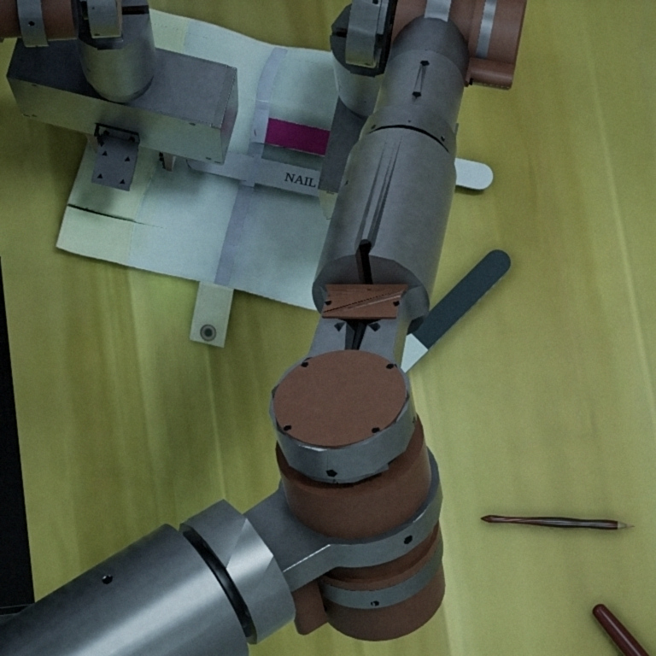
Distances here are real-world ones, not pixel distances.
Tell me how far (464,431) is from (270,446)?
0.458 ft

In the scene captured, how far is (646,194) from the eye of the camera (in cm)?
136.2

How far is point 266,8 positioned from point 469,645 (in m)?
0.495

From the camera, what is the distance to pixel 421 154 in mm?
929

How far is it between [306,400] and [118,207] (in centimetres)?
53.1

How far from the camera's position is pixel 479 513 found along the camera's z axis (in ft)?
4.286

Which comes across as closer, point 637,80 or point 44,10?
point 44,10

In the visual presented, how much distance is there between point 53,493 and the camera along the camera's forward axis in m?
1.299

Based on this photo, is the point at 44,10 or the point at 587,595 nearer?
the point at 44,10

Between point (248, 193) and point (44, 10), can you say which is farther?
point (248, 193)

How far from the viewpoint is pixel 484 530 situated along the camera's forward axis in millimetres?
1304

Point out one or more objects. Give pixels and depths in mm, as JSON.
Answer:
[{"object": "light grey nail file", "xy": [279, 172], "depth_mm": 1346}, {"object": "red handled powder brush", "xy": [627, 639], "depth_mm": 1277}, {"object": "slender dark brown stick", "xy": [569, 524], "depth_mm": 1299}]

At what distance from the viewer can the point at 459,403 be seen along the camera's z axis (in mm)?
1323

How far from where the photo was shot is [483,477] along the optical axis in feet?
4.304

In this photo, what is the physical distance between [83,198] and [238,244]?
117 mm

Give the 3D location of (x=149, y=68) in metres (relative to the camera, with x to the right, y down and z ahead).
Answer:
(-0.112, -0.163, 1.154)

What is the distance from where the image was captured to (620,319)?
134.0cm

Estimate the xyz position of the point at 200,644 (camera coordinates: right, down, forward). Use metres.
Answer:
(-0.056, 0.139, 0.808)
